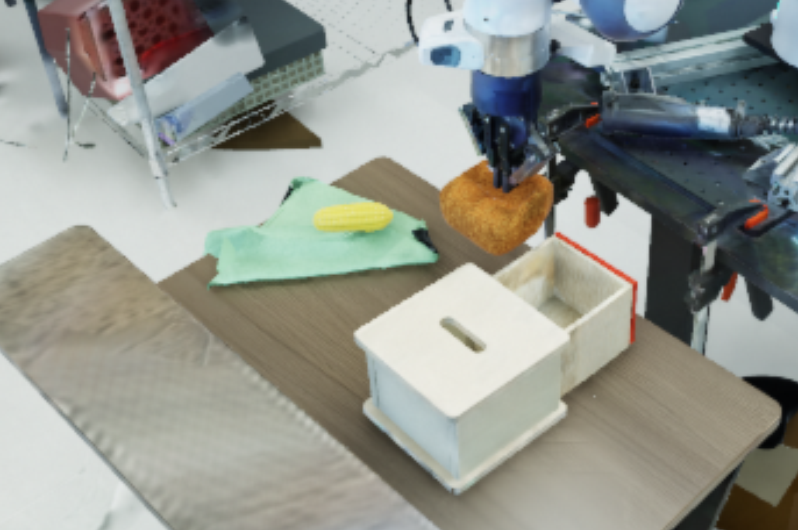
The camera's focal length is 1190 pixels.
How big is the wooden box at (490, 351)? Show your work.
True span ≈ 28.3 cm
Edge pixels: (384, 430), (609, 264)
Span in pixels = √((609 - 384)² + (430 - 264)²) = 280 px
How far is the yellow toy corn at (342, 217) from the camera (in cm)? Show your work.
True span ≈ 9.2 cm
Edge pixels: (314, 217), (393, 217)
Span in pixels = 393 - 314 = 79 px
Depth = focal length · true span / span in pixels = 1190 · 9.2 / 79 = 138.6 cm
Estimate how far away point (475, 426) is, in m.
1.095
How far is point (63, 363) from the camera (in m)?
1.088
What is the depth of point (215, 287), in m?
1.351
